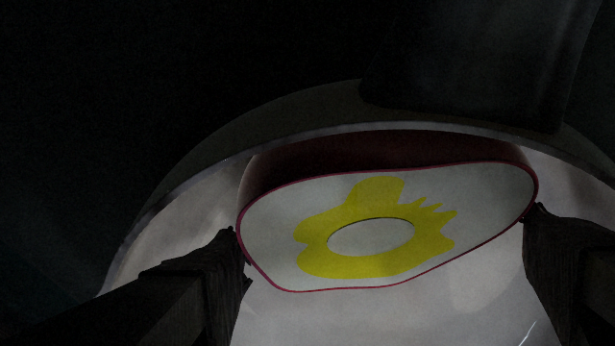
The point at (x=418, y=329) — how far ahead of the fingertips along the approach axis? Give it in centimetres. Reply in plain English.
Around 1.8 centimeters forward.
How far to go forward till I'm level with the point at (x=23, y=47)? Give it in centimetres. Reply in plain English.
That'd be 1.3 centimeters.
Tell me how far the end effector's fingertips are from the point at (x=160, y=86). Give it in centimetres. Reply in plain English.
My estimate: 5.5 centimeters.
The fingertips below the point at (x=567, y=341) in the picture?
No.
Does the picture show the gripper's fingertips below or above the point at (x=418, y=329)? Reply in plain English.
The gripper's fingertips appear above the point at (x=418, y=329) in the picture.
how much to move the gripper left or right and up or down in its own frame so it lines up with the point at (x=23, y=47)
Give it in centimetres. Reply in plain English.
You'd move 7.2 centimeters left and 3.6 centimeters up.
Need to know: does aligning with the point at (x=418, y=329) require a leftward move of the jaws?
No.
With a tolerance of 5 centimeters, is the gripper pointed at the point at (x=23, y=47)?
No.
